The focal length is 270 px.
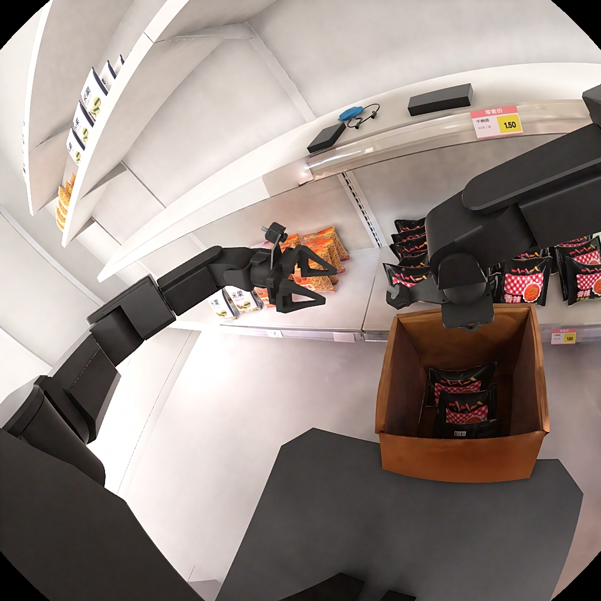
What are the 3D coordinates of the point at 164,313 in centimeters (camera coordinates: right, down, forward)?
(-25.6, 2.4, 46.1)

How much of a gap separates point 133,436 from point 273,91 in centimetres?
180.4

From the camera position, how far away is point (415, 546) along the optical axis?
0.28 metres

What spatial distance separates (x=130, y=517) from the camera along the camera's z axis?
0.337ft

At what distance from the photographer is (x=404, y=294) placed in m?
0.33

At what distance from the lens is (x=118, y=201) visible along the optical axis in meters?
1.25

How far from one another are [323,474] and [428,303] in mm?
516

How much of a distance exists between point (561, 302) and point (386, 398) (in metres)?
0.54

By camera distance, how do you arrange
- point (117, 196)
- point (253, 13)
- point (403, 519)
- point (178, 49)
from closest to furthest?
point (403, 519) < point (178, 49) < point (253, 13) < point (117, 196)

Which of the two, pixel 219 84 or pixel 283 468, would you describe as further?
pixel 219 84

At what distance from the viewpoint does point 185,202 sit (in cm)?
83.2

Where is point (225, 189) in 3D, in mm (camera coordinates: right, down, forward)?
(-174, -258, 574)

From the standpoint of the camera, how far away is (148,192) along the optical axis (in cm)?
109.2

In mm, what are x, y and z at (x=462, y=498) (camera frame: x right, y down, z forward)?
(256, 313, 290)

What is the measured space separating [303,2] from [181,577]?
0.85m

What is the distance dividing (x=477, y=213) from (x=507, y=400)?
1.969 feet

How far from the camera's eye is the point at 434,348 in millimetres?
553

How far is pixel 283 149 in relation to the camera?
1.743 ft

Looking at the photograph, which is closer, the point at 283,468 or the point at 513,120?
the point at 513,120

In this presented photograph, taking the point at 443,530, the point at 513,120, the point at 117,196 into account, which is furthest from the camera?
the point at 117,196

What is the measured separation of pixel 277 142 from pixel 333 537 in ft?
2.95

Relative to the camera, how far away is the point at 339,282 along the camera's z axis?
928 millimetres

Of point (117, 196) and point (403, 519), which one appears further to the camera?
point (117, 196)
